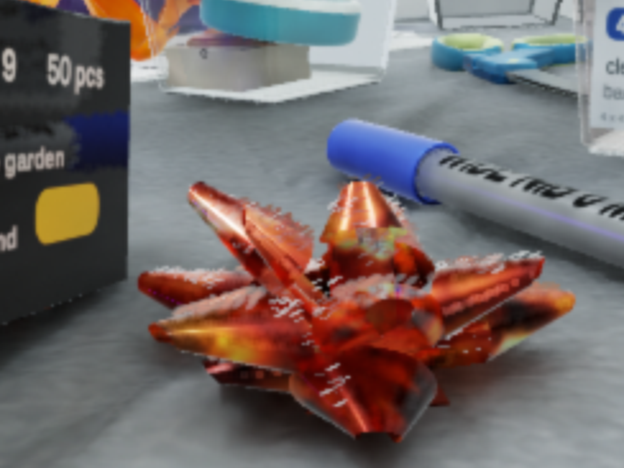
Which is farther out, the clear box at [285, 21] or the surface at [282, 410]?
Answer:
The clear box at [285, 21] lies farther out.
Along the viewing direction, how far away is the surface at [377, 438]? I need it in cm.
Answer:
Somewhere near 13.3 cm.
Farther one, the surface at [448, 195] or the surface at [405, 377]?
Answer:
Probably the surface at [448, 195].
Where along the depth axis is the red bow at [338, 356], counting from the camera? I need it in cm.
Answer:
Looks like 13.0 cm.
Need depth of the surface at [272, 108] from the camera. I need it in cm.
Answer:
Approximately 41.7 cm.
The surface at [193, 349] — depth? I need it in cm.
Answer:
Around 12.2 cm.
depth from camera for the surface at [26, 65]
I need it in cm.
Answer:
Its depth is about 15.3 cm.
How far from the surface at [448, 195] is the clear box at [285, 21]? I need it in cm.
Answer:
They're about 18.9 cm apart.
